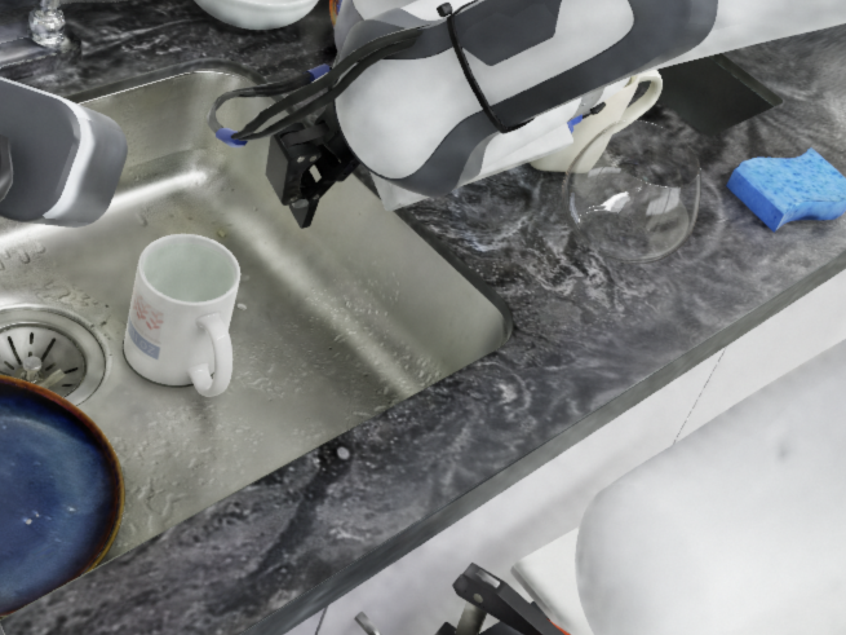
Do you know how wide the white mug at 162,351 is? Write numbers in words. eight centimetres
Roughly how long would you say the white mug at 162,351 is? Write numbers in words. thirteen centimetres
I need the width of the clear cup at 619,199. Write numbers in words. twelve centimetres
What's the straight distance from the clear cup at 619,199 over to the blue sponge at 815,180? Write numbers in words. twenty-nine centimetres
What's the z-distance of the blue sponge at 815,180 from the camera? Write numbers in words. one hundred forty-three centimetres
